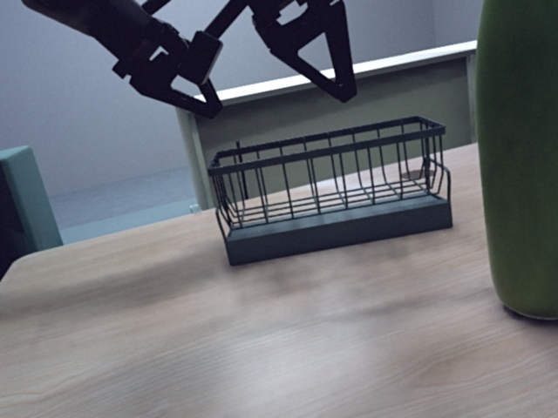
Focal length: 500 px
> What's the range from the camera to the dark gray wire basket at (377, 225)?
around 496 millimeters
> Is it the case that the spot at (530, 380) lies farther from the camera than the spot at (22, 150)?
no
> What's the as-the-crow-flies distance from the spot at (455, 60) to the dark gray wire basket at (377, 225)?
around 1807 millimeters
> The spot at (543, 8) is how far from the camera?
around 265 millimeters
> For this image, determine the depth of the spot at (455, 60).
around 2067 millimeters
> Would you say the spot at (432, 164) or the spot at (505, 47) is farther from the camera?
the spot at (432, 164)
